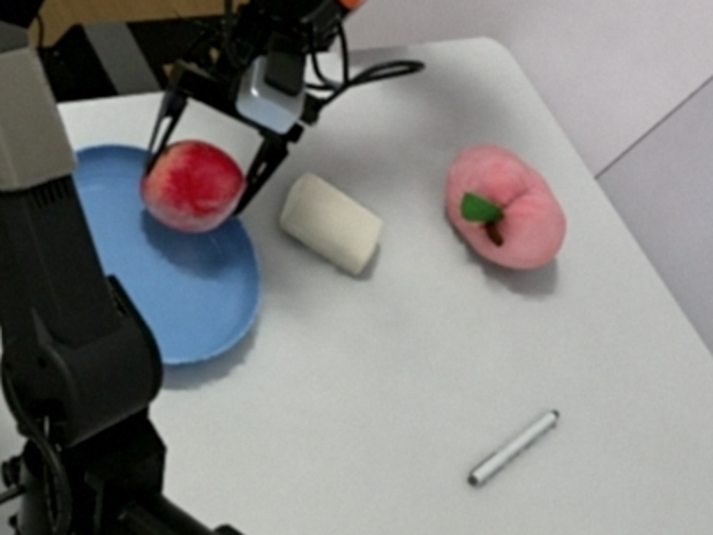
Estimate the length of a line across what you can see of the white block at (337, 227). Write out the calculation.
True size ~ 9.1 cm
Opposite edges: (287, 194), (374, 251)
Size in the image = sqrt((374 - 287)**2 + (251 - 194)**2) = 104 px
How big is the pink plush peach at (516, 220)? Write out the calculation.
True size ~ 12.8 cm
Opposite edges: (455, 158), (553, 257)
Size in the image = sqrt((553 - 455)**2 + (257 - 158)**2) = 139 px
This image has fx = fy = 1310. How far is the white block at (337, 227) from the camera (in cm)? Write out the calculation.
Depth = focal length * true size / size in the image = 1310 * 9.1 / 104 = 114.6 cm
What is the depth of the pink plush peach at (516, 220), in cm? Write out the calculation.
Depth = focal length * true size / size in the image = 1310 * 12.8 / 139 = 120.6 cm
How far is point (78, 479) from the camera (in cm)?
65.2
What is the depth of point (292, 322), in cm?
108.2
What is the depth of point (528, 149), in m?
1.380
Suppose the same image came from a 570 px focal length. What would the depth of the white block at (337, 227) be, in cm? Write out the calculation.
Depth = focal length * true size / size in the image = 570 * 9.1 / 104 = 49.9 cm
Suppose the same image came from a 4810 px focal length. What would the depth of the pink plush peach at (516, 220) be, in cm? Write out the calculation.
Depth = focal length * true size / size in the image = 4810 * 12.8 / 139 = 442.9 cm
